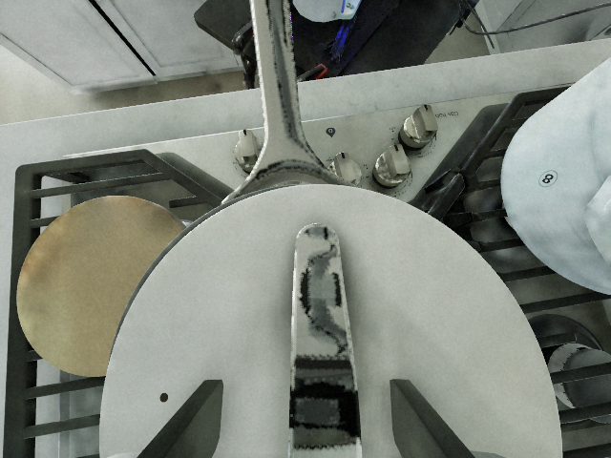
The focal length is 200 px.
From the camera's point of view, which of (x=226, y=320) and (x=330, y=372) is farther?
(x=226, y=320)

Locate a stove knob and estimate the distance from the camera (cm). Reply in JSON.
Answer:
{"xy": [412, 132], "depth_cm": 24.9}

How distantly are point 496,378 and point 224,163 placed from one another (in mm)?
306

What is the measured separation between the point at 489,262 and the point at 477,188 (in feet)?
0.407

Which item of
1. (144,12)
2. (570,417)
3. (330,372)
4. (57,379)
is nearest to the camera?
(330,372)

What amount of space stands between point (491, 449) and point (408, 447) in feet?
0.170

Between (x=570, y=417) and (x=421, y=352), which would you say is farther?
(x=570, y=417)

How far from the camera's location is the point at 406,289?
9.2 cm

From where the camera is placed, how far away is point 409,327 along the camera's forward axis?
89 millimetres

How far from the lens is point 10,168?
278mm

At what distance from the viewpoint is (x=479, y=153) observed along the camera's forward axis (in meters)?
0.232

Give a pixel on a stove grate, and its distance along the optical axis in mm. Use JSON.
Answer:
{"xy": [24, 356], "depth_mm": 202}

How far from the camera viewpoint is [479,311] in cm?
9.0

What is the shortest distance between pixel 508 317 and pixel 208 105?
15.05 inches

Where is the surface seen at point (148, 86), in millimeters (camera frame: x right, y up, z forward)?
(-1076, 978, 1350)

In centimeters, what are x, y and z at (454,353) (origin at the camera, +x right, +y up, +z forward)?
(6.6, -5.5, 8.7)

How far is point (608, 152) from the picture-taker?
13.0 centimetres

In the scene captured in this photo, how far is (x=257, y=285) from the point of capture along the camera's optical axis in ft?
0.313

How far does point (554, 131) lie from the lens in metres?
0.168
